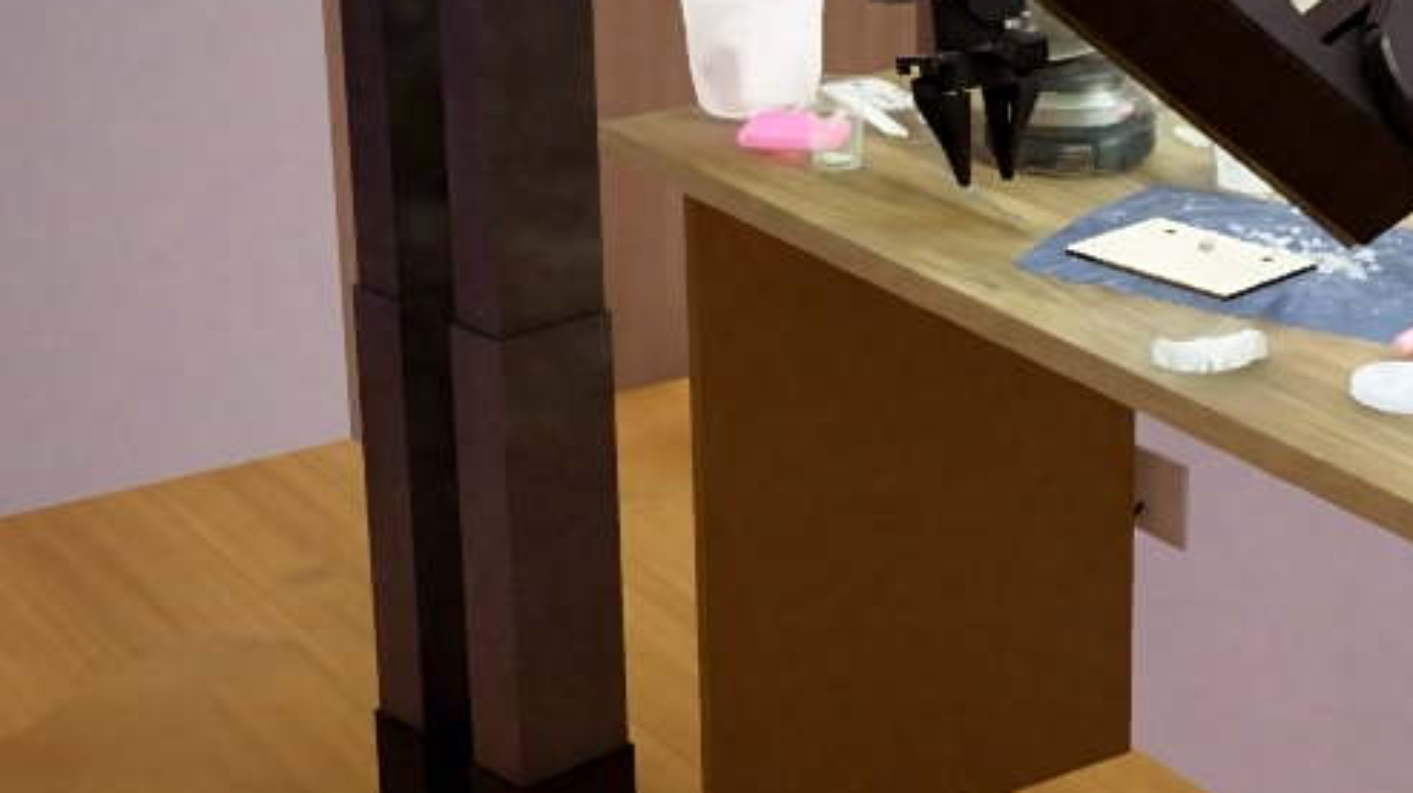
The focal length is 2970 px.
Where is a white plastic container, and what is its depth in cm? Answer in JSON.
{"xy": [768, 27], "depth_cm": 243.7}
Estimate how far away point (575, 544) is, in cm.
165.4
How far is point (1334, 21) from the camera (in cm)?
170.3
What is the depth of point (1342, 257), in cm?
211.5
